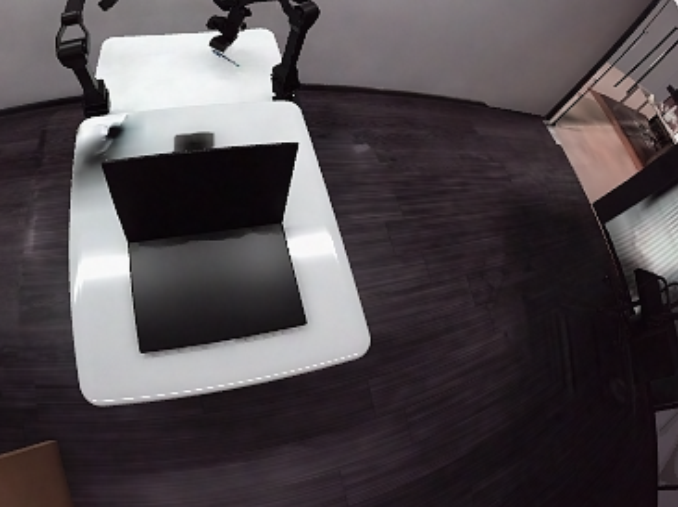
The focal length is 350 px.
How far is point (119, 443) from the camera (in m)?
1.110
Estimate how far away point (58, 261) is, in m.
1.366
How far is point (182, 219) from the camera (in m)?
0.744
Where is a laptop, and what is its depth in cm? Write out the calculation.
Pixel: (228, 232)
Edges: (127, 256), (285, 234)
Span in pixels = √((285 − 127)² + (256 − 234)²) = 160 px
Actual span ≈ 37.9 cm
Distance = focal length × actual span / span in pixels = 350 × 37.9 / 160 = 82.9 cm
